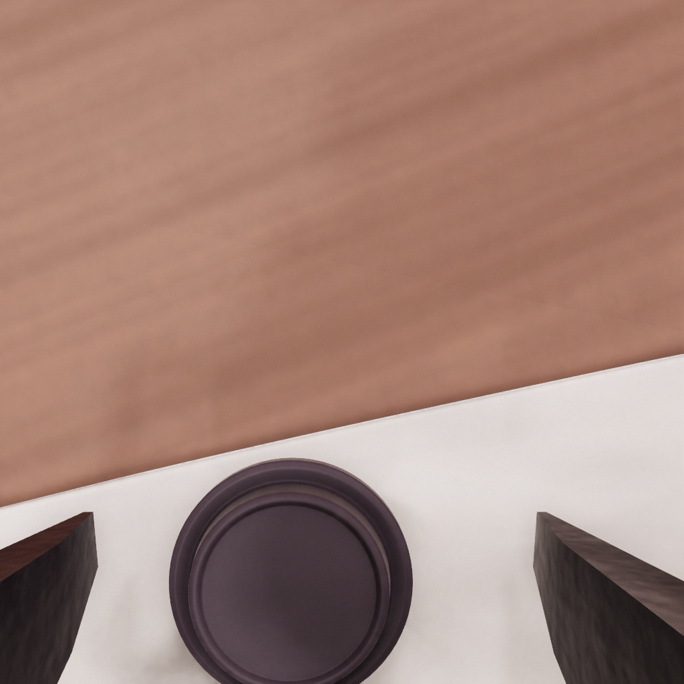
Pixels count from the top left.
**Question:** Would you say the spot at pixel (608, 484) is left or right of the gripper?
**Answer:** right

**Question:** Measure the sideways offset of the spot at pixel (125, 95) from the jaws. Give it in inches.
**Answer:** 1.6 left

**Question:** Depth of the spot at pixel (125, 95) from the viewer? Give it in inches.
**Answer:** 6.5

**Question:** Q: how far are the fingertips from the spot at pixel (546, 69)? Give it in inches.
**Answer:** 4.2

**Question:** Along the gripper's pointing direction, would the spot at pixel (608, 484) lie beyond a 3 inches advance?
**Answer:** Nope

